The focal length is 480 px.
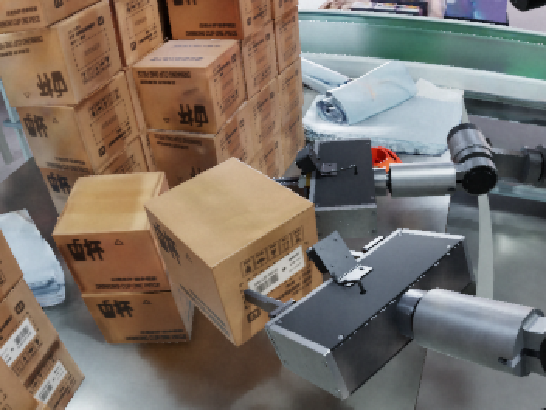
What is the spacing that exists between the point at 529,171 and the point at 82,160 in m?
0.66

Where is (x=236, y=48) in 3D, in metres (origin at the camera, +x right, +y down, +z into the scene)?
(-0.068, -0.272, 0.807)

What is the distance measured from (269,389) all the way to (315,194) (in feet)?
1.01

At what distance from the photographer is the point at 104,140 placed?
73.3 cm

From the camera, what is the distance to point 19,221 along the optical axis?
1005 mm

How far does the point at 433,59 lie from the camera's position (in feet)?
5.36

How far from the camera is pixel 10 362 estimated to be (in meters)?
0.54

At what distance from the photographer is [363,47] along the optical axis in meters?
1.78

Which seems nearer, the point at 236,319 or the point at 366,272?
the point at 366,272

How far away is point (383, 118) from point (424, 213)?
0.40m

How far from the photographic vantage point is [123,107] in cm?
76.3

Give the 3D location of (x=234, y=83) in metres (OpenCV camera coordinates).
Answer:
(-0.070, -0.214, 0.826)

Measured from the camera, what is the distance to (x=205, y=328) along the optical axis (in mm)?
769

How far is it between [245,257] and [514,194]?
5.009ft

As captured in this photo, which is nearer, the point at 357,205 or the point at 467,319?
the point at 467,319

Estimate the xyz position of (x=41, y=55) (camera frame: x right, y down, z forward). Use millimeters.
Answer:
(-342, -213, 618)

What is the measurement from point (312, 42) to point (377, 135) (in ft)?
2.88

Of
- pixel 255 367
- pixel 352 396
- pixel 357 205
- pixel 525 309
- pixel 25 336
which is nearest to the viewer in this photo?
pixel 525 309

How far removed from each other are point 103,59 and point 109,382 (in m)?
0.50

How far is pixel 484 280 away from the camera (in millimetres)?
1539

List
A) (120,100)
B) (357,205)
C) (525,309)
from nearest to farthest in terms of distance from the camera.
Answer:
(525,309) < (357,205) < (120,100)

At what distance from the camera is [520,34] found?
5.858ft

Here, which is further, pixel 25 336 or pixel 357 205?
pixel 25 336
